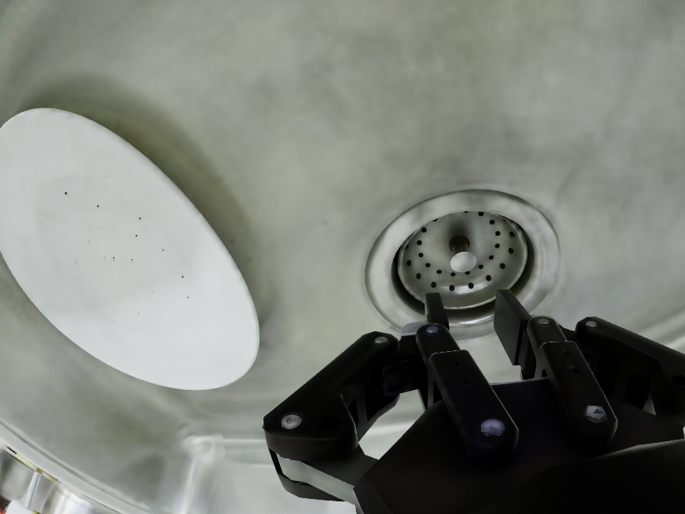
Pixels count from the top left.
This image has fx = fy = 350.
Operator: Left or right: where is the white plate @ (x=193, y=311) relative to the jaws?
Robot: Left.
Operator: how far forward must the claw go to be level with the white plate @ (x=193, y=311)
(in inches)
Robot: About 0.8 inches.
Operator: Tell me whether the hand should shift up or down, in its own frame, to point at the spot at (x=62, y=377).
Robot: Down.
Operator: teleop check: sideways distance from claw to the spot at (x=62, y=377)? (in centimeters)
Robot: Left by 34.2 centimeters.
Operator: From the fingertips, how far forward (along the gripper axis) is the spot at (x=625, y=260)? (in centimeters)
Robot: About 2.4 centimeters.
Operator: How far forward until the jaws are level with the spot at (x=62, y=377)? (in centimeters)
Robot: About 0.7 centimeters.
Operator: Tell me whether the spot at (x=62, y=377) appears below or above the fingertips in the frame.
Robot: Below.
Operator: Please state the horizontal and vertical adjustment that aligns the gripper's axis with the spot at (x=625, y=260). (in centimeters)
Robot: Right by 10.8 centimeters, up by 1.7 centimeters.
